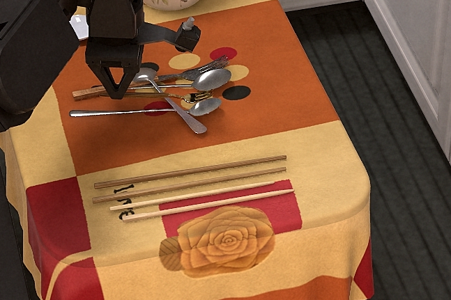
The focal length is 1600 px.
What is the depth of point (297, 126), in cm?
206.9
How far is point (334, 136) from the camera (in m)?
2.054
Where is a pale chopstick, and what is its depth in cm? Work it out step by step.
Position in the image: (276, 193)
Edges: (122, 219), (294, 191)
Span in pixels = sqrt((294 - 122)**2 + (219 - 191)**2) = 174 px
True span ~ 21.5 cm
Depth = focal length * true span / span in pixels = 1600 * 21.5 / 174 = 197.7 cm
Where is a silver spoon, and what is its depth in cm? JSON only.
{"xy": [224, 75], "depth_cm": 212.3}
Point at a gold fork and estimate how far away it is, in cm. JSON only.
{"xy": [189, 97], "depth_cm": 206.0}
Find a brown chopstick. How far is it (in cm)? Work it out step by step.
Position in the image: (104, 198)
Edges: (92, 201), (286, 168)
Span in pixels = sqrt((286 - 92)**2 + (201 - 168)**2) = 197 px
True span ~ 24.6 cm
Depth = focal length * true span / span in pixels = 1600 * 24.6 / 197 = 199.8 cm
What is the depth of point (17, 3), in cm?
177.8
